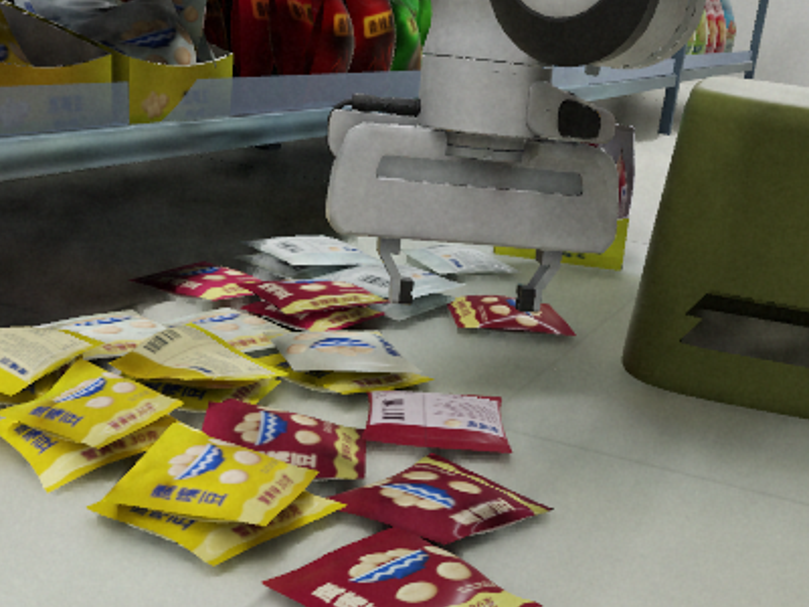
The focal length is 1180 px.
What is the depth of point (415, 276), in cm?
118.0
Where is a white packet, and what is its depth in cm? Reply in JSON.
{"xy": [310, 251], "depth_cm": 122.4}
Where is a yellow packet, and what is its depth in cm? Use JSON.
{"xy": [160, 357], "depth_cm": 87.4}
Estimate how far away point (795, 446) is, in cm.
95.3
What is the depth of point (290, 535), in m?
0.697
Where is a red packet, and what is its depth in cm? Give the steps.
Location: (391, 419)
Endpoints: (368, 415), (501, 424)
Size in the image = √((501 - 368)² + (424 - 415)²) = 133 px
Physical size ≈ 9.8 cm
Depth = focal length · physical size / size in the image = 1180 · 9.8 / 133 = 86.9 cm
